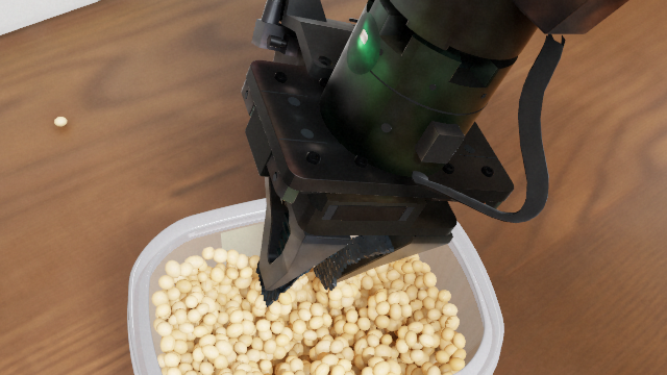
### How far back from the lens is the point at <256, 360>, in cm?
Roughly 36.2 cm.

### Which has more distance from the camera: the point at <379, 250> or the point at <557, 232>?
The point at <557, 232>.

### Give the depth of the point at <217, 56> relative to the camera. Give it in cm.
Roughly 55.3 cm.

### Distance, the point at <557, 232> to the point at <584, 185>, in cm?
Roughly 4.7 cm.

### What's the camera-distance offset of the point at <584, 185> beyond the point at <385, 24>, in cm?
Roughly 24.1 cm.

